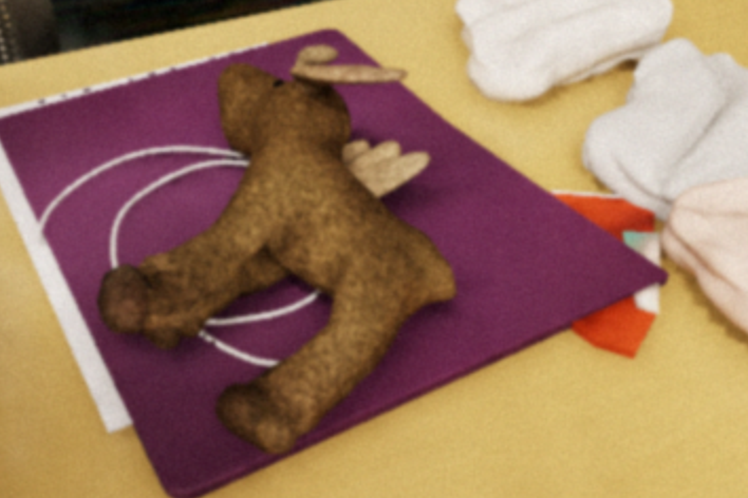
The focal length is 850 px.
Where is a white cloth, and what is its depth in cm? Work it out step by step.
Pixel: (529, 15)
Opposite edges: (469, 51), (673, 9)
Size in pixels = √((673 - 469)² + (51 - 9)²) = 208 px
Real size ≈ 13.9 cm
Depth = focal length · real size / size in pixels = 850 · 13.9 / 208 = 56.8 cm
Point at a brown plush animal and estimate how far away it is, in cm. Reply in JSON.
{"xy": [324, 178], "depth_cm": 37.8}
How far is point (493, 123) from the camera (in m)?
0.53
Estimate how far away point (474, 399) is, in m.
0.37
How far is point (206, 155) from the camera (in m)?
0.48
